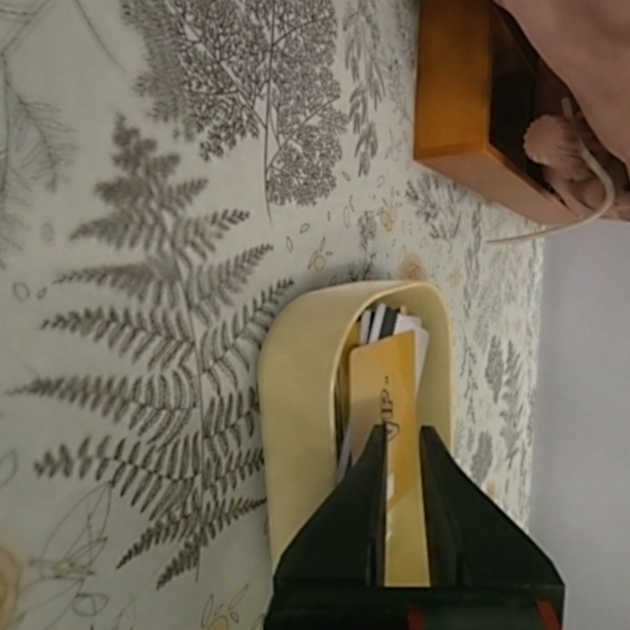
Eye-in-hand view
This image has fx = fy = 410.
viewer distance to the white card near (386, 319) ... 191mm.
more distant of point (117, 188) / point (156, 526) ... Point (156, 526).
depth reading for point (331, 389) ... 150mm.
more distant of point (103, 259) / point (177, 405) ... Point (177, 405).
